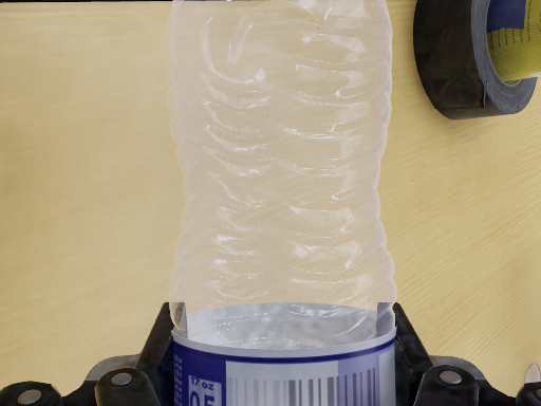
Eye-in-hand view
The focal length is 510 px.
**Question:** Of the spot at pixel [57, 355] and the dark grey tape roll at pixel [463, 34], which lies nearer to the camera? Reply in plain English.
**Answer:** The spot at pixel [57, 355] is nearer the lens.

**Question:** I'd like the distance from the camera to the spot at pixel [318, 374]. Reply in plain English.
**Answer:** The depth is 11.7 cm.

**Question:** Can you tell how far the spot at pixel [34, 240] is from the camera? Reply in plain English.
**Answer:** That's 21.8 cm.

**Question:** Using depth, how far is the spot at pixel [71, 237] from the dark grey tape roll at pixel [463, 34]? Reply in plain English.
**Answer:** Somewhere around 30.7 cm.

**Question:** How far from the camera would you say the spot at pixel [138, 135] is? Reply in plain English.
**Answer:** Looks like 25.0 cm.

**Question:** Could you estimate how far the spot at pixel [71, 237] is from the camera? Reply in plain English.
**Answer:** Roughly 22.9 cm from the viewpoint.

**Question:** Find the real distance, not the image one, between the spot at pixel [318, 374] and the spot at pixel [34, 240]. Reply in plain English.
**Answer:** Straight line: 15.3 cm.

